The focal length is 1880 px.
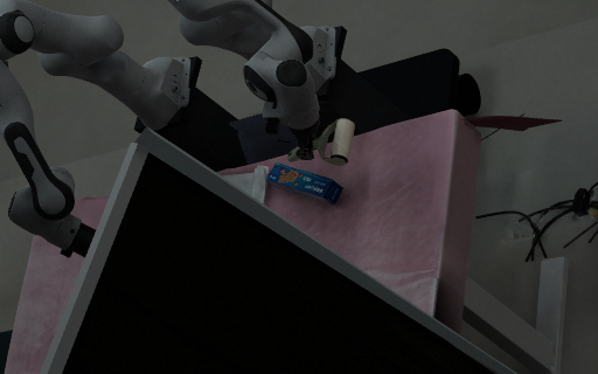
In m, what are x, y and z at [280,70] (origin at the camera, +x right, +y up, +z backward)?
(-0.041, 0.260, -4.206)

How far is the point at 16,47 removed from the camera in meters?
4.554

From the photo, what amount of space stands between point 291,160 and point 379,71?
1.071m

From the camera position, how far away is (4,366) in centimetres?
548.5

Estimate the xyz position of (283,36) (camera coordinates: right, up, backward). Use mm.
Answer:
(-36, 343, -4290)

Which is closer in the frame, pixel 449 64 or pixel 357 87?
pixel 357 87

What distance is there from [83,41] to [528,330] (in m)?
1.345

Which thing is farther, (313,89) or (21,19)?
(21,19)

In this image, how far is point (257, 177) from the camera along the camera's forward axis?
15.534ft

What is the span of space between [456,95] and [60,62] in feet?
3.803

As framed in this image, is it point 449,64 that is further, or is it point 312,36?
point 449,64

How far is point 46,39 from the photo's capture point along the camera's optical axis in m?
4.734

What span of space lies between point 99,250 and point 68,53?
5.092ft

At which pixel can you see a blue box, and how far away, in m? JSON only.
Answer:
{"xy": [318, 185], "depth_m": 4.552}

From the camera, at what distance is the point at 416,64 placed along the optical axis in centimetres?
544.7

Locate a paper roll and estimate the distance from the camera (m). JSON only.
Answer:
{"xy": [345, 129], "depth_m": 4.424}

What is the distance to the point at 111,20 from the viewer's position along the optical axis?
4.829 metres

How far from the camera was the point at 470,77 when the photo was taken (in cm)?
538.8

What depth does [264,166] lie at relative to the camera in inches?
186.02
